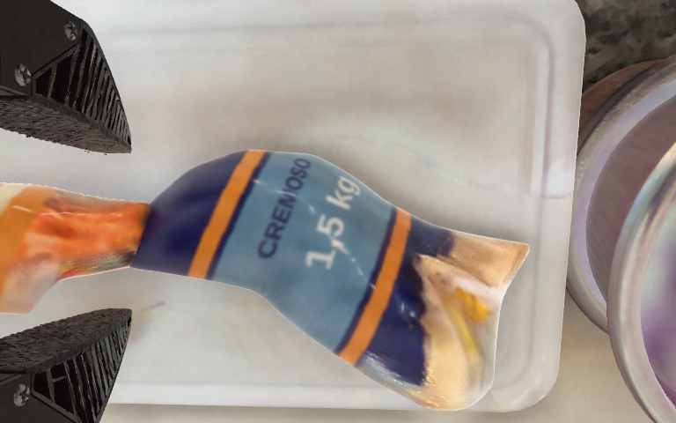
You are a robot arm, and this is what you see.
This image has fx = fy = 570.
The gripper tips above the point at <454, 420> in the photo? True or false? true
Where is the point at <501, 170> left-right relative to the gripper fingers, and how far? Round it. 0.14 meters right
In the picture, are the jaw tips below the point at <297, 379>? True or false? false
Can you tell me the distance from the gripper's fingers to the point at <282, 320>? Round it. roughly 0.08 meters
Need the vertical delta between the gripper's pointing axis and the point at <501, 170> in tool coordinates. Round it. 0.02 meters up
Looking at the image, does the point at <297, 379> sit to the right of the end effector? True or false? true
